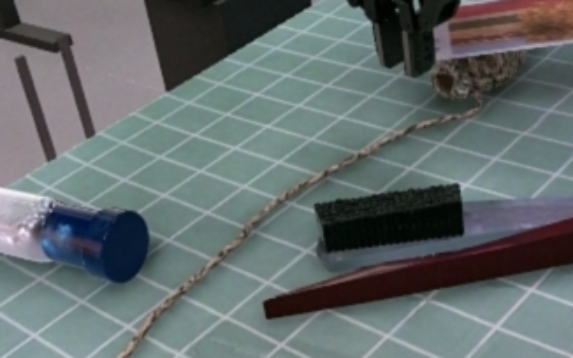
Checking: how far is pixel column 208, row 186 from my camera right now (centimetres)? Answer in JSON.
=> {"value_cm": 72.2}
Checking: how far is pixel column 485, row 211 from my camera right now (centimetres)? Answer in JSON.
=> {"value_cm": 62.5}
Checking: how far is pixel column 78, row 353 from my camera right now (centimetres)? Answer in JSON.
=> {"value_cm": 57.9}
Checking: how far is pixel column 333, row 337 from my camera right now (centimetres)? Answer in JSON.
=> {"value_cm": 55.8}
